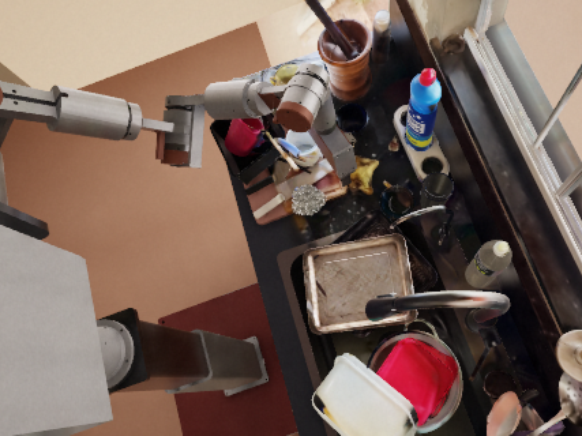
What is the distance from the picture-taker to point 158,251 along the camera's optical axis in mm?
2449

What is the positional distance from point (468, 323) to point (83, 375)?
2.643ft

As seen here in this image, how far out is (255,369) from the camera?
178.4 centimetres

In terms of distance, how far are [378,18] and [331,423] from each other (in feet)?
3.143

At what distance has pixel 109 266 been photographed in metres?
2.475

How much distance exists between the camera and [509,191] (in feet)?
3.166

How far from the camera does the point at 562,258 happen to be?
90.9cm

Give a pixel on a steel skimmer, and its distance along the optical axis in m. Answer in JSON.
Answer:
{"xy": [579, 395], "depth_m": 0.866}

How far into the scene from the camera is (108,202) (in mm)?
2591

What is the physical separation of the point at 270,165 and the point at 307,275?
12.50 inches

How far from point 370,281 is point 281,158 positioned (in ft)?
1.313

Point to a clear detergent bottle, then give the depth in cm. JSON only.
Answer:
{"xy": [483, 277], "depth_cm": 105.0}

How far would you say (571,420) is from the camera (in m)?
0.861

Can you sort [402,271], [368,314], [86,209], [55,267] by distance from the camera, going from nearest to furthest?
[55,267] → [368,314] → [402,271] → [86,209]

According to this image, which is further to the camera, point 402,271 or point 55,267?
point 402,271

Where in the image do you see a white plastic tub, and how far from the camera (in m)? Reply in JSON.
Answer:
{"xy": [365, 402], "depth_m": 1.056}

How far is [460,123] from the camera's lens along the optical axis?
109.9 centimetres

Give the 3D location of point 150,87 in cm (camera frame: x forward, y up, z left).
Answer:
(276.7, 73.0, 78.7)

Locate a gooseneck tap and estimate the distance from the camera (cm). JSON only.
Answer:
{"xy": [489, 299], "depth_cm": 77.2}

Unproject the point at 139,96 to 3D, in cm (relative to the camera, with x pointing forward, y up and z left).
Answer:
(276.4, 68.3, 84.7)

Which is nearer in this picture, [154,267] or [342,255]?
[342,255]
